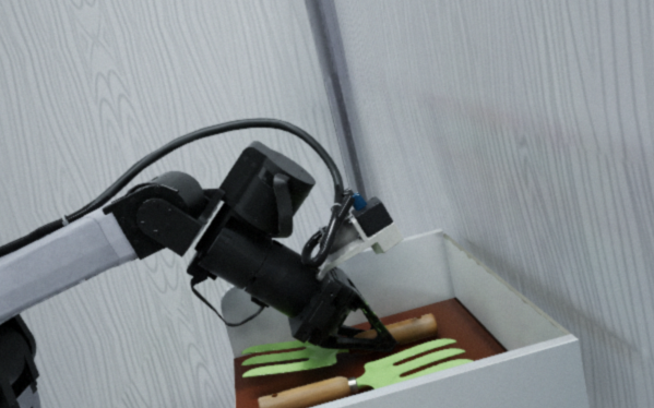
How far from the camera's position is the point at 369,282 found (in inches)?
31.40

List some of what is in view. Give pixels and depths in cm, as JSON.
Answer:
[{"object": "green hand fork", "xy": [311, 350], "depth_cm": 72.9}]

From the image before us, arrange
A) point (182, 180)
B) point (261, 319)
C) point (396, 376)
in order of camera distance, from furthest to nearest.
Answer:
1. point (261, 319)
2. point (182, 180)
3. point (396, 376)

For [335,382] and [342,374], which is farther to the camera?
[342,374]

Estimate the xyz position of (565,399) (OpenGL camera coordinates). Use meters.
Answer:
(0.165, -0.136, -0.503)

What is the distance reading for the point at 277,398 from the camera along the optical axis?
0.64 meters

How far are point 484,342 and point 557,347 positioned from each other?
20.3cm

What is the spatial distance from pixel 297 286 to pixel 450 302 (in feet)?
0.69

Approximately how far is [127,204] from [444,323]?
34.2 centimetres

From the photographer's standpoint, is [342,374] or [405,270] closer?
[342,374]

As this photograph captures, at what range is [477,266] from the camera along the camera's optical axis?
69.5 cm

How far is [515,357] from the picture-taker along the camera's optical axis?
492 millimetres

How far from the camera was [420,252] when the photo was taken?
0.80m

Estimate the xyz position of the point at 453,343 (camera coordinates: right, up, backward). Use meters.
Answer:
(0.118, -0.130, -0.678)

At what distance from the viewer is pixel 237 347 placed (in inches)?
31.11

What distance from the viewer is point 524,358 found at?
0.49 m

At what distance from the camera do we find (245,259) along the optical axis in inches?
26.16

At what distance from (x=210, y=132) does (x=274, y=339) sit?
0.778 ft
